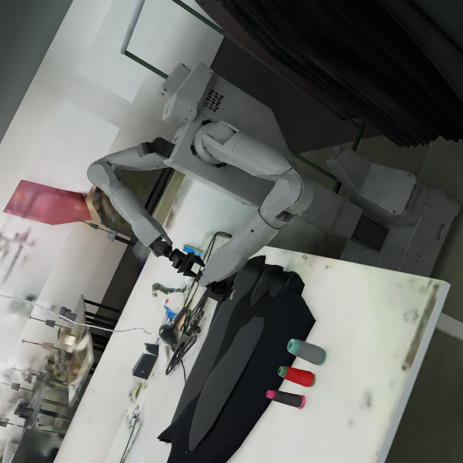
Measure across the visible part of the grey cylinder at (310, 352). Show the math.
Actual span ≈ 11.9 cm
Opposite edges: (287, 345), (326, 358)
Span in pixels = √((326 - 287)² + (358 - 345)²) = 41 px
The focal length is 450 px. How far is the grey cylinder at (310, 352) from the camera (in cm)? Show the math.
Distance from the camera = focal length · actual span / span in pixels = 450 · 11.9 / 41 = 130.6 cm
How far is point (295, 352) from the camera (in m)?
1.24
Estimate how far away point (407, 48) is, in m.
1.15
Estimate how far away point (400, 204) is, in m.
2.02
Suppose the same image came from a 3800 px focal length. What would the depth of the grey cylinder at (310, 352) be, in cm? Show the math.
Distance from the camera = focal length · actual span / span in pixels = 3800 · 11.9 / 41 = 1102.9 cm
